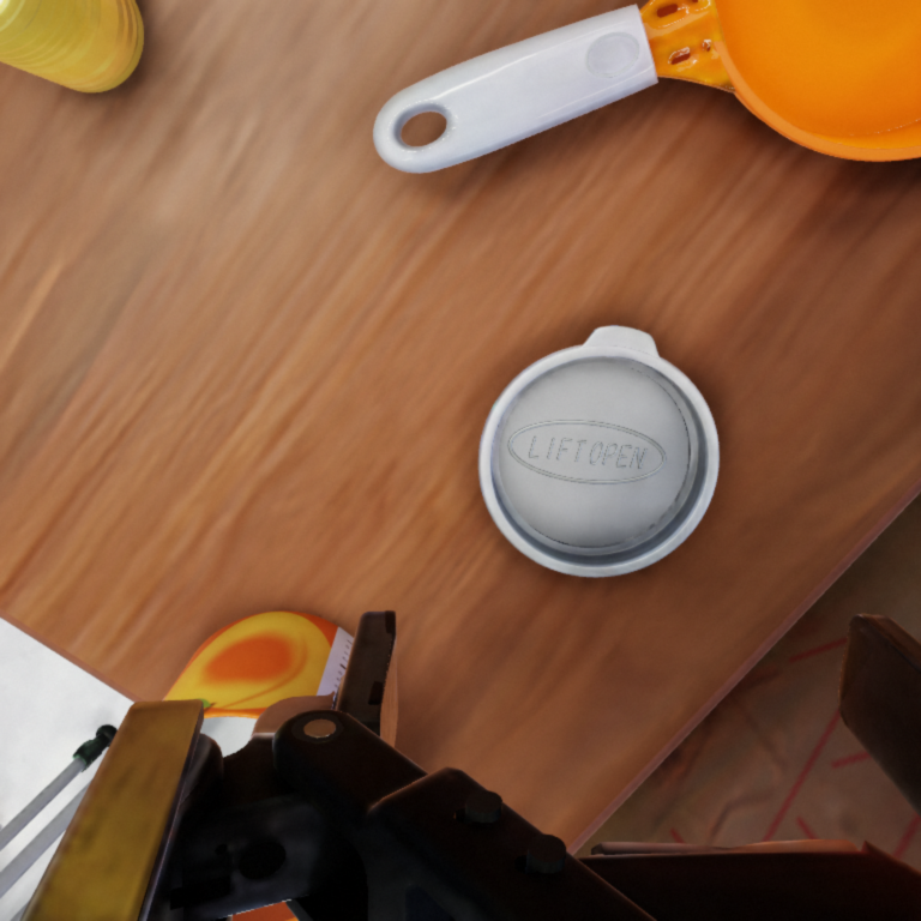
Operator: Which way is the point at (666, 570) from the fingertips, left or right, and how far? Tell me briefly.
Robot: It comes to 30 millimeters right.
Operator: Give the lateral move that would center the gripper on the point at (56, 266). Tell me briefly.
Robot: 140 millimeters left, roughly.
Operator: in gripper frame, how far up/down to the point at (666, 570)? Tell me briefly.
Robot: It's 17 millimeters down in the gripper's frame.
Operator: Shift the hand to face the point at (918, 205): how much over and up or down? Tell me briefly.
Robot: You'd go 90 millimeters right and 86 millimeters up.
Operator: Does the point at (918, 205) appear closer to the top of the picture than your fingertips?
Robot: Yes.
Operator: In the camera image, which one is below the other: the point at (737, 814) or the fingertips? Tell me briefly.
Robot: The point at (737, 814) appears below the fingertips in the camera image.
